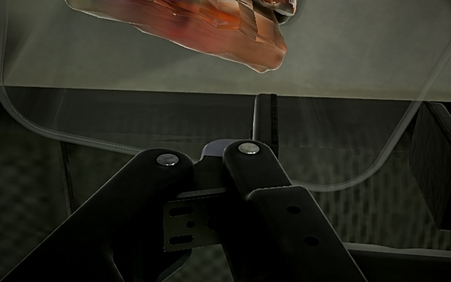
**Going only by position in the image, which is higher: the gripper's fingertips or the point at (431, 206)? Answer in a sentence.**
In the image, the gripper's fingertips appear higher than the point at (431, 206).

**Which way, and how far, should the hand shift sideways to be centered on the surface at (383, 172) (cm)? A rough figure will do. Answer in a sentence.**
I need to move sideways to line up with the surface at (383, 172), and the move is 9 centimeters right.

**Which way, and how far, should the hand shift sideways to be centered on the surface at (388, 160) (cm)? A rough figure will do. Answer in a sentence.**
I need to move sideways to line up with the surface at (388, 160), and the move is 9 centimeters right.

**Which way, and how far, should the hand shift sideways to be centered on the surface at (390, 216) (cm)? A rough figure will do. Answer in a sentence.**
I need to move sideways to line up with the surface at (390, 216), and the move is 10 centimeters right.

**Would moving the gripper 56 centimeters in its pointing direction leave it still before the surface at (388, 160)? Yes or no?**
no

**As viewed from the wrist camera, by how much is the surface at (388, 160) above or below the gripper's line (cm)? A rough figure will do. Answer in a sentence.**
The vertical component of the surface at (388, 160)'s offset from the gripper axis, in the wrist image, is 17 centimeters down.

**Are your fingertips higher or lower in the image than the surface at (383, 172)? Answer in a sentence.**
The fingertips are higher in the image.

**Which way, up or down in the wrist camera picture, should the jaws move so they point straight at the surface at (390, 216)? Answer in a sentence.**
To face the surface at (390, 216) head-on, the arm should shift in its camera frame down.

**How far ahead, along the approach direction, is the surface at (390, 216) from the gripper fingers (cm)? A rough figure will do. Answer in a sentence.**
Ignoring sideways offset, the surface at (390, 216) is ahead of the fingertips along the approach axis by 27 centimeters.

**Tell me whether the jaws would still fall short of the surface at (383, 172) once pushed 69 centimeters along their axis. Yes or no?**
no

